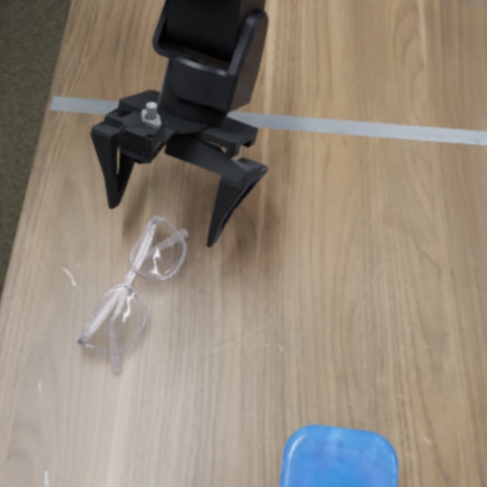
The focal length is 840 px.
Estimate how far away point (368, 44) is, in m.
0.944
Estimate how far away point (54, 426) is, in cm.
66.3
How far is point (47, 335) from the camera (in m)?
0.705
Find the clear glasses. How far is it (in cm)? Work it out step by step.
Position in the image: (163, 260)
Edge pixels: (100, 352), (171, 224)
Size in pixels = √((171 − 100)² + (352 − 224)²) = 146 px
Physical size ≈ 12.9 cm
Depth = focal length × physical size / size in pixels = 840 × 12.9 / 146 = 74.2 cm
